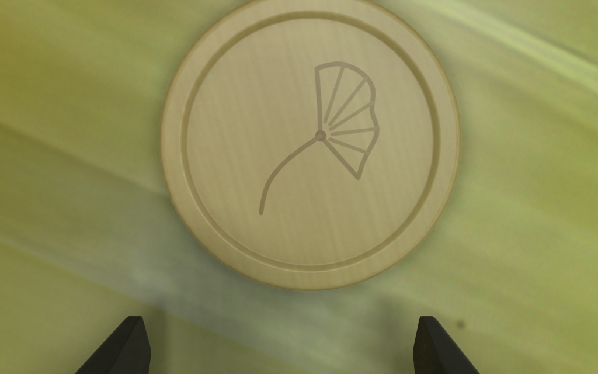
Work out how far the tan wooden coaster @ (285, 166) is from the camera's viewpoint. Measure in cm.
about 14.0 centimetres

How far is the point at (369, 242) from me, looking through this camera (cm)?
about 14.2 centimetres

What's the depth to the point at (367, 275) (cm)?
about 14.2 centimetres

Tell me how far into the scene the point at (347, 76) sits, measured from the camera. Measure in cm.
about 13.6 centimetres

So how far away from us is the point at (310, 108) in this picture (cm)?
about 13.8 centimetres

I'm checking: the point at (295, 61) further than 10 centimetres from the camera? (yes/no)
yes

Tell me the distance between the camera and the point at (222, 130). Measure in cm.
about 13.8 centimetres

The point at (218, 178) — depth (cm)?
about 14.0 centimetres

